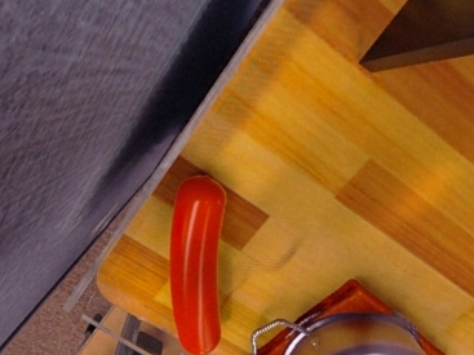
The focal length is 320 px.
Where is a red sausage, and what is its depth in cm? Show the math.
Position in the image: (202, 284)
Opposite edges: (169, 264), (217, 266)
Span in the image = √((217 - 169)² + (266 - 264)²) = 48 px
Physical span ≈ 2.6 cm
Distance from the camera = focal length · physical span / span in the image = 320 · 2.6 / 48 = 17.3 cm
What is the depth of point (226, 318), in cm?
21.0
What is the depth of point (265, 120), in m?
0.170
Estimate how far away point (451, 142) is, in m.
0.174
